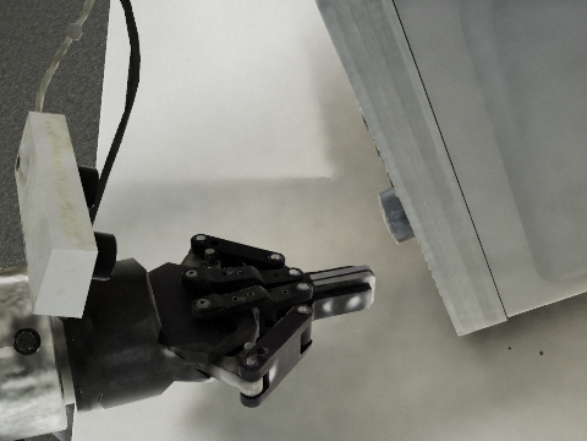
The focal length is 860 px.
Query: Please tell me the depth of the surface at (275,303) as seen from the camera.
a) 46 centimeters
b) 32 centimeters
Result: a
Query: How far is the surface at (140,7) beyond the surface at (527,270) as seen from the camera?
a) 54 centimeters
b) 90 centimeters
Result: a
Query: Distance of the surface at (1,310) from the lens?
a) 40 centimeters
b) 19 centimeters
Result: a
